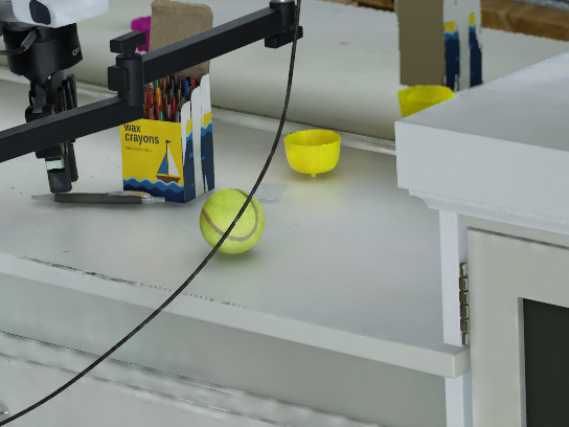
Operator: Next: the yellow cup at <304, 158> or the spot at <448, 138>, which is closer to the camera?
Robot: spot at <448, 138>
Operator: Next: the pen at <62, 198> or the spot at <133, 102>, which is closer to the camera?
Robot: spot at <133, 102>
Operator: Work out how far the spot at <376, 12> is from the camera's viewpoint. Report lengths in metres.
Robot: 4.14
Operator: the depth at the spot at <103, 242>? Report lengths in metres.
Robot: 3.94
